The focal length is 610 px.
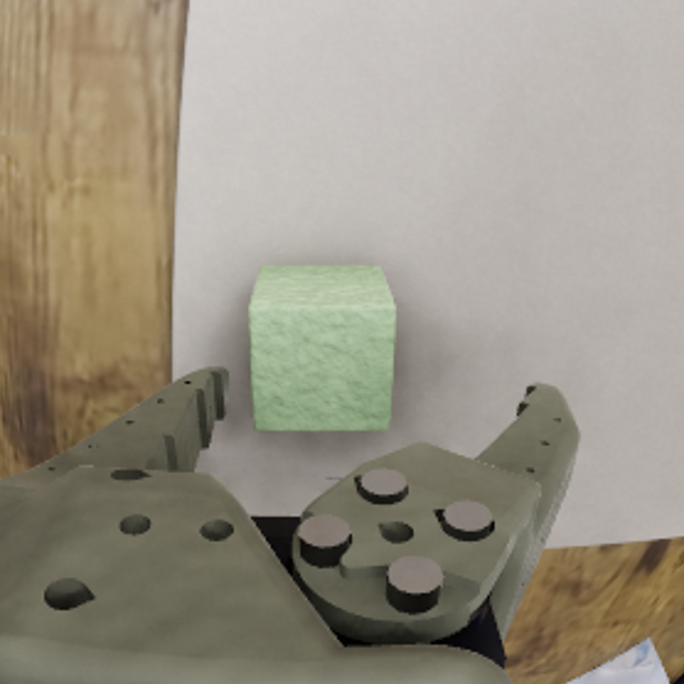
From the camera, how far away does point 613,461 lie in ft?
0.663

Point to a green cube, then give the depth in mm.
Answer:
(306, 377), 144 mm

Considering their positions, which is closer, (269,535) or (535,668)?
(269,535)

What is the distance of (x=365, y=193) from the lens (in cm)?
16.0

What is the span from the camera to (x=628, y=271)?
0.568 feet

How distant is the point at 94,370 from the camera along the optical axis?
0.627ft

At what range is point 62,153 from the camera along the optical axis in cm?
16.2

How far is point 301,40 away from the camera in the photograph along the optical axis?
143 millimetres

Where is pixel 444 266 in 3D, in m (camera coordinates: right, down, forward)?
(0.029, -0.021, 0.169)

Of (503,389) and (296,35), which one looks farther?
(503,389)

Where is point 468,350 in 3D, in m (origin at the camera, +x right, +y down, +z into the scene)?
(0.038, 0.003, 0.180)

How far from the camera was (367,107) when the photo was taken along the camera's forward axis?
0.150 m

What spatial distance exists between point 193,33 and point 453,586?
0.143 meters

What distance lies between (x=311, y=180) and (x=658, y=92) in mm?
105

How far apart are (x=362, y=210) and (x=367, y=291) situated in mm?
28

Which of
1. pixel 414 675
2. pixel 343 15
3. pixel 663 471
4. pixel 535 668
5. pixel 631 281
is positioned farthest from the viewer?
pixel 535 668

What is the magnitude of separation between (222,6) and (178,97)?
0.101 feet

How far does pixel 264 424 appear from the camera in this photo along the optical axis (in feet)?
0.488
